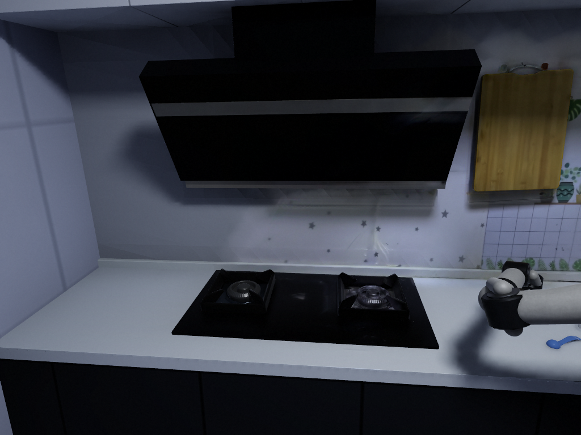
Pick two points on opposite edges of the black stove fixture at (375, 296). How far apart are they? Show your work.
True size ≈ 21.5 cm
Edge pixels: (337, 295), (405, 297)
Size in the image = sqrt((405 - 337)^2 + (297 - 295)^2) = 68 px
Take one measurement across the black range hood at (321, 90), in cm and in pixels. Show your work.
True size ≈ 89.7 cm
Edge pixels: (144, 90), (474, 90)
Size in the image = 474 - 144 = 330 px
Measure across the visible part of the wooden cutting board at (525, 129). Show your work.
True size ≈ 27.7 cm
Edge pixels: (477, 126), (565, 132)
Size in the image = sqrt((565 - 477)^2 + (132 - 126)^2) = 88 px
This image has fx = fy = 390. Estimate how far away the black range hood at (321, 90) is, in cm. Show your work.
Distance = focal length * true size / size in the image = 390 * 89.7 / 330 = 106.0 cm
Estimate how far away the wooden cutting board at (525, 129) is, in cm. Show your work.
Distance = focal length * true size / size in the image = 390 * 27.7 / 88 = 122.8 cm
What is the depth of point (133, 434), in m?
1.137
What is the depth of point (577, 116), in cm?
124.7
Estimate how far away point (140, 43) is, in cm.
133.9
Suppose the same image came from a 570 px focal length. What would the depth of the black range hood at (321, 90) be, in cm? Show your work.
Distance = focal length * true size / size in the image = 570 * 89.7 / 330 = 154.9 cm
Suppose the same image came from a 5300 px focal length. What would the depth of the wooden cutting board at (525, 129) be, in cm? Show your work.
Distance = focal length * true size / size in the image = 5300 * 27.7 / 88 = 1668.3 cm
